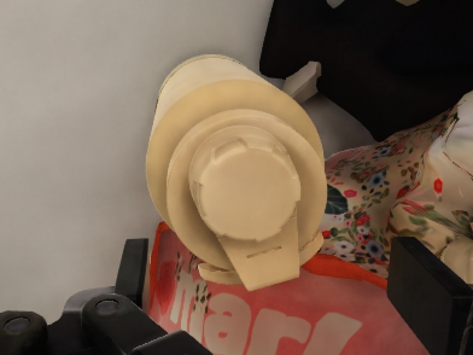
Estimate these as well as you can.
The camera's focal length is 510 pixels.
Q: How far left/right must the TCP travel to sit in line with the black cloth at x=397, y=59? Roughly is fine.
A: right: 0.13 m
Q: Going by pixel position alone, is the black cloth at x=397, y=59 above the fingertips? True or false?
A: true
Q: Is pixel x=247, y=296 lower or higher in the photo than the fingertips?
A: lower
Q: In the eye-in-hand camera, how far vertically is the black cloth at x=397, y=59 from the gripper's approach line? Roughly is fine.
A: up: 0.05 m
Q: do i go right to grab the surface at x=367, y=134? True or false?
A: true
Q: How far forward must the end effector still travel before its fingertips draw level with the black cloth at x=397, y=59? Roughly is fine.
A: 0.22 m
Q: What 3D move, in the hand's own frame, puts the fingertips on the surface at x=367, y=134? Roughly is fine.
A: right: 0.14 m / down: 0.02 m / forward: 0.28 m
